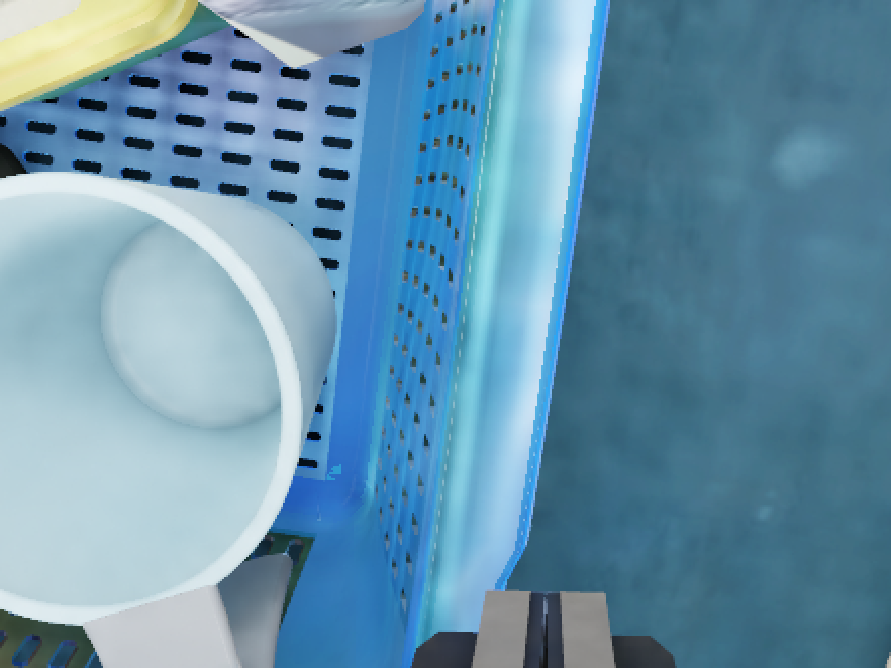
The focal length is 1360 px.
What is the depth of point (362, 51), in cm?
33.1
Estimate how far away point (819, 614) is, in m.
0.36
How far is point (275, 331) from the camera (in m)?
0.24
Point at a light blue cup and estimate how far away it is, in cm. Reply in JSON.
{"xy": [87, 447], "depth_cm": 30.6}
